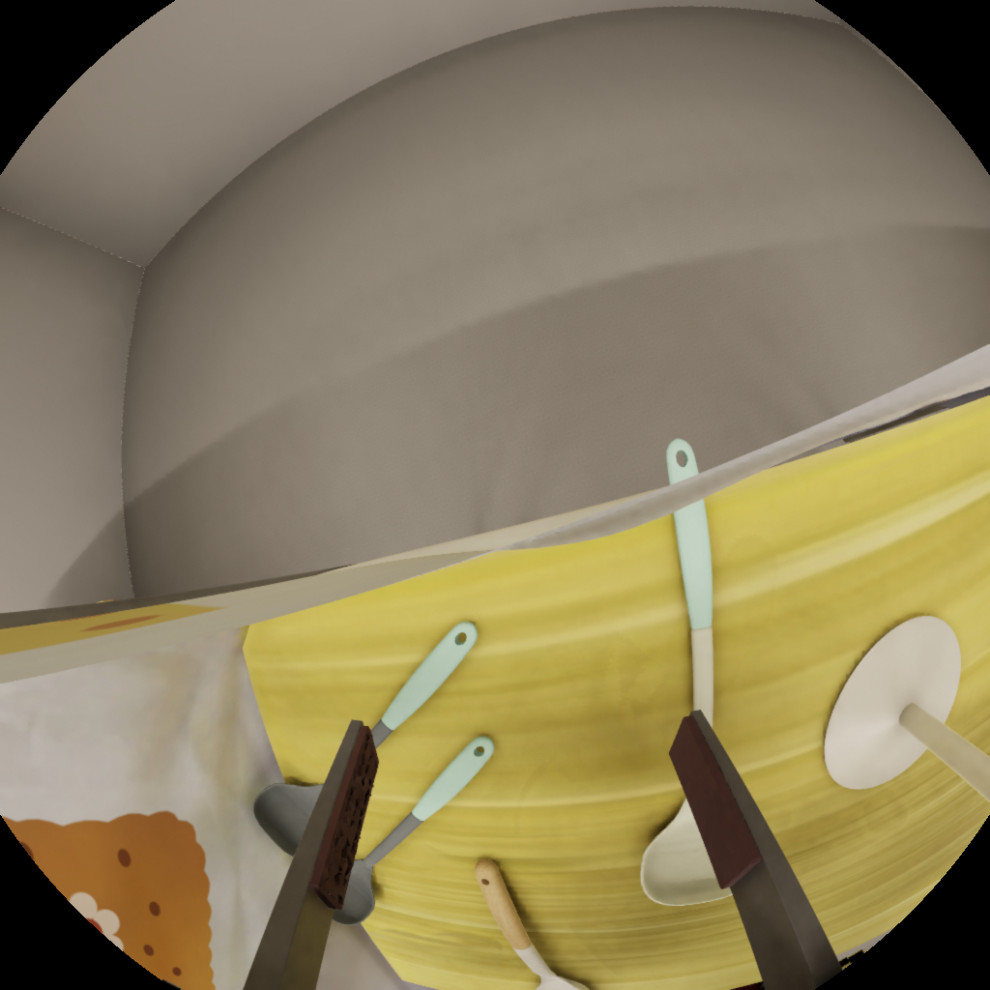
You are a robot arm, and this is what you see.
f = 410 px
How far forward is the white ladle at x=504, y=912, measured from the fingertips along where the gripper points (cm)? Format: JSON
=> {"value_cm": 2.6}
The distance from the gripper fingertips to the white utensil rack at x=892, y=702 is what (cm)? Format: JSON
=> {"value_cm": 27.6}
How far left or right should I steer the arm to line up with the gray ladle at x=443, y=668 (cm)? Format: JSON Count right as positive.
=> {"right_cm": -4.5}
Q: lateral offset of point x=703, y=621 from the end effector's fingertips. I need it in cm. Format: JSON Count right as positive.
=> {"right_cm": 11.1}
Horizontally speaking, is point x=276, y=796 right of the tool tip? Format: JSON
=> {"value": false}
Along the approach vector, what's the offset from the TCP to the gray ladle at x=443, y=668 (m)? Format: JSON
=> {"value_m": 0.131}
